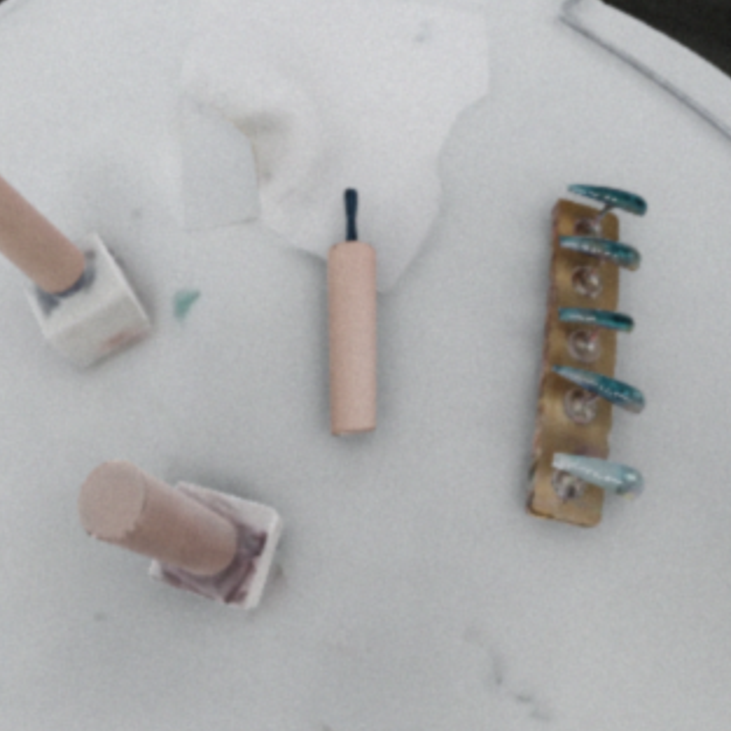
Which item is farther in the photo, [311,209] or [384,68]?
[384,68]

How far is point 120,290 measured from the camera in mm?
178

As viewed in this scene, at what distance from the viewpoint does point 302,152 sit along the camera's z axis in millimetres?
225

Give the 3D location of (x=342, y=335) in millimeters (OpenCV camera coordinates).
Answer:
(-7, -9, 190)

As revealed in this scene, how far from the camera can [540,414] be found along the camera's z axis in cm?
19.3

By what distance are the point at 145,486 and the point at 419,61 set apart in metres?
0.222

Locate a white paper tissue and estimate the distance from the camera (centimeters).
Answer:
(349, 115), 23.7 centimeters

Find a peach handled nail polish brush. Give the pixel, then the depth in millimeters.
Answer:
(346, 325), 191 millimeters

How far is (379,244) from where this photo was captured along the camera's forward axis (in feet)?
0.709

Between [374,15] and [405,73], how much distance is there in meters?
0.041

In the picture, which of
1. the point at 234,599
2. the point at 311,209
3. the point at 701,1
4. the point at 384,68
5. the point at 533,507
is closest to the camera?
the point at 701,1

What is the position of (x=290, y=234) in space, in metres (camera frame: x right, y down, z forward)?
(-0.024, -0.046, 0.217)

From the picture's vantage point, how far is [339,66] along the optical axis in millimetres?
246

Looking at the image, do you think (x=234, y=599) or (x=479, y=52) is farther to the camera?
(x=479, y=52)

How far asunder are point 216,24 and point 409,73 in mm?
86

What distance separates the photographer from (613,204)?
19.2cm

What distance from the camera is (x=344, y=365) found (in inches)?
7.38

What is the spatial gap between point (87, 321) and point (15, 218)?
0.047m

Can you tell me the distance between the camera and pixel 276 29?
0.255 meters
